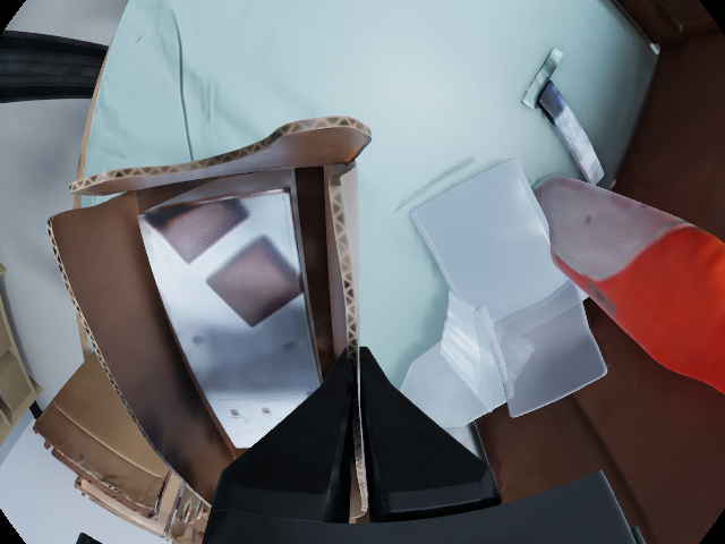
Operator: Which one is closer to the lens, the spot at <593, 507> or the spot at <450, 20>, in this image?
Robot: the spot at <593, 507>
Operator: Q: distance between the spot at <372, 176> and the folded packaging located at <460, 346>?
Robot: ~7.2 inches
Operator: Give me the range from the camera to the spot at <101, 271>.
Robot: ~3.3 inches
